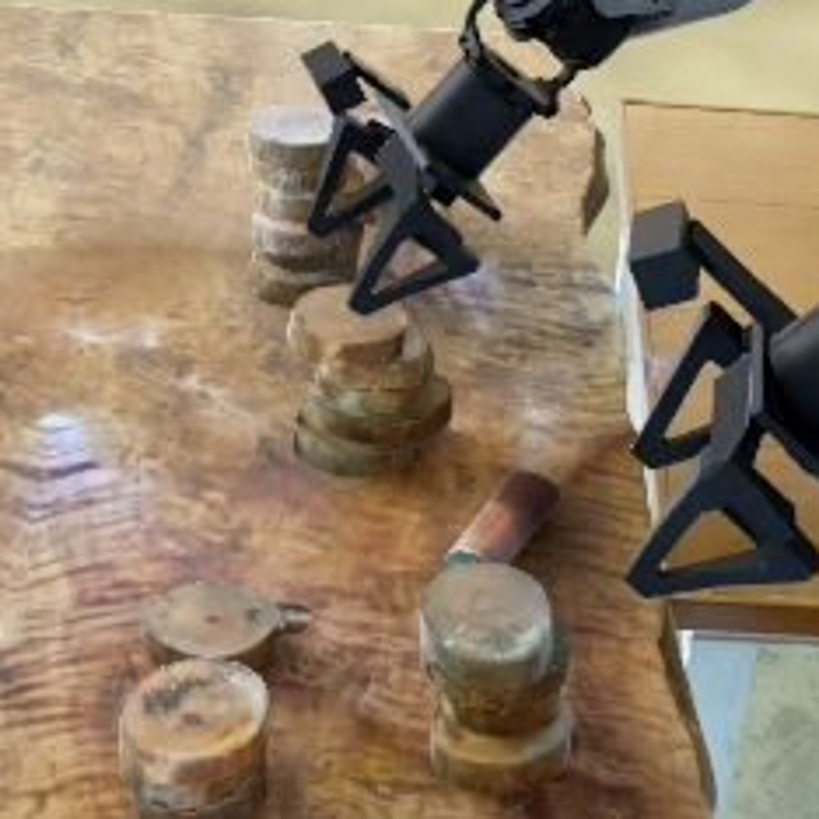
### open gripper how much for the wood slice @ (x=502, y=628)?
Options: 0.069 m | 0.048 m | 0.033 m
0.069 m

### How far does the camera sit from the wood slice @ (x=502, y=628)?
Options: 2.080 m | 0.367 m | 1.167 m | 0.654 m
1.167 m

